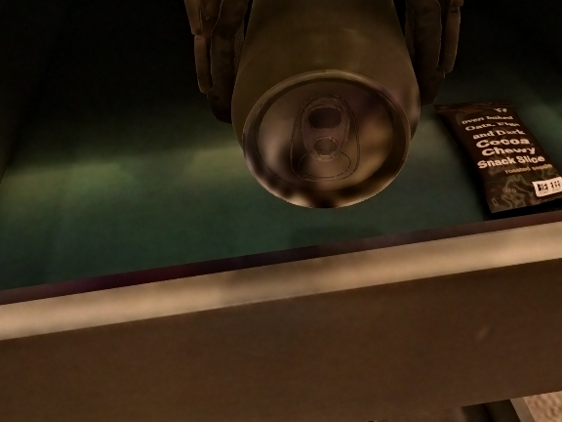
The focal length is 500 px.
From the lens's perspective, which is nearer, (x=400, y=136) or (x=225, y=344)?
(x=400, y=136)

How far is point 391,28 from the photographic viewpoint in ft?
0.560

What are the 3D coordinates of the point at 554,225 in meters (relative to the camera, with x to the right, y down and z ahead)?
(0.114, 0.006, 0.210)

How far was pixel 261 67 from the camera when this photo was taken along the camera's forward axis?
0.158 meters

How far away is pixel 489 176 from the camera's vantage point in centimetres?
35.7

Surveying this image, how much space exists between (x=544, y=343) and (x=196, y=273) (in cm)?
17.3

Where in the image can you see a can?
[301, 94]

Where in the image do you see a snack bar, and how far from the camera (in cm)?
(497, 166), 36.1 cm

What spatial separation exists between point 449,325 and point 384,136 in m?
0.104

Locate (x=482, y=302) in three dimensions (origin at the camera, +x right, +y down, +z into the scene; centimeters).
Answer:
(8.5, 3.9, 21.3)

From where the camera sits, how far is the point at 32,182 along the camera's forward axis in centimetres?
39.8

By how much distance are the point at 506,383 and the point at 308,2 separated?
8.87 inches

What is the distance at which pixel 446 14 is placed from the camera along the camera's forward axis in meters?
0.172

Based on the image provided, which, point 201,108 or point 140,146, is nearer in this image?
point 140,146

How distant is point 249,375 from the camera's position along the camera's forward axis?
9.01 inches

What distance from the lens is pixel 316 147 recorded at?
0.550 ft

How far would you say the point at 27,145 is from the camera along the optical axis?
435 millimetres

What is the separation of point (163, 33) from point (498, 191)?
415mm

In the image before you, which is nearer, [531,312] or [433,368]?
[531,312]
